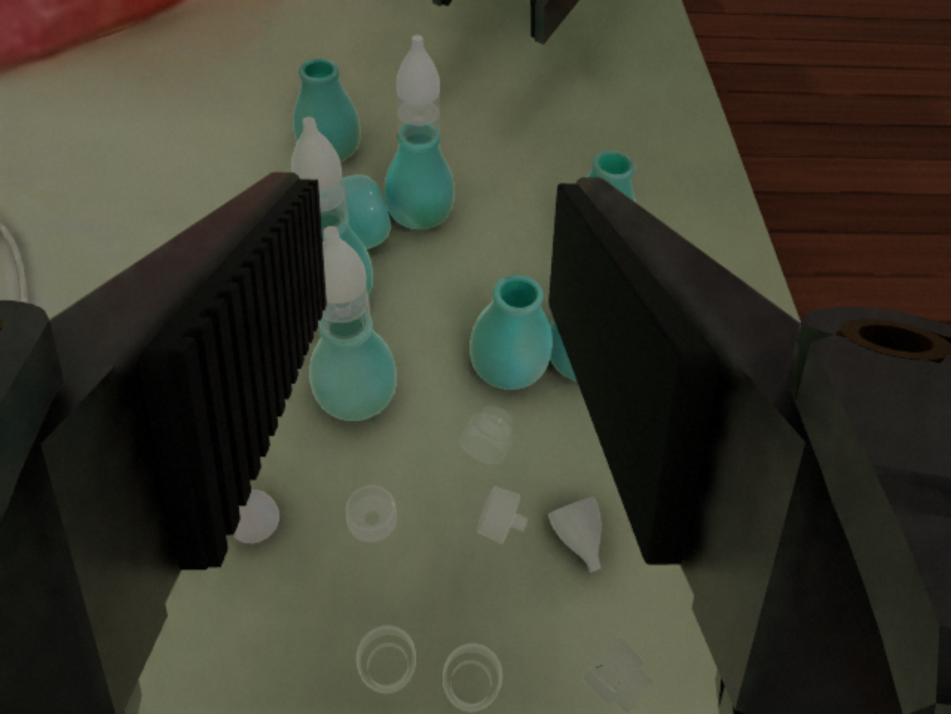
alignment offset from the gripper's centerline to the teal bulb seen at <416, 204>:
left 1 inch and down 2 inches
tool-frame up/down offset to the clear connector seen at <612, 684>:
down 7 inches
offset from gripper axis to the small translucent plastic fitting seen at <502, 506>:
right 1 inch, down 5 inches
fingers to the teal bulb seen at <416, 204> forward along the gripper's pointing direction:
10 inches
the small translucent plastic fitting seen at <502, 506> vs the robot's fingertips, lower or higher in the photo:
lower
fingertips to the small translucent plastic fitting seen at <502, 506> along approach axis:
4 inches
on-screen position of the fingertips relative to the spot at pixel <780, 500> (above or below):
above
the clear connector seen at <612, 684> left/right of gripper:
right
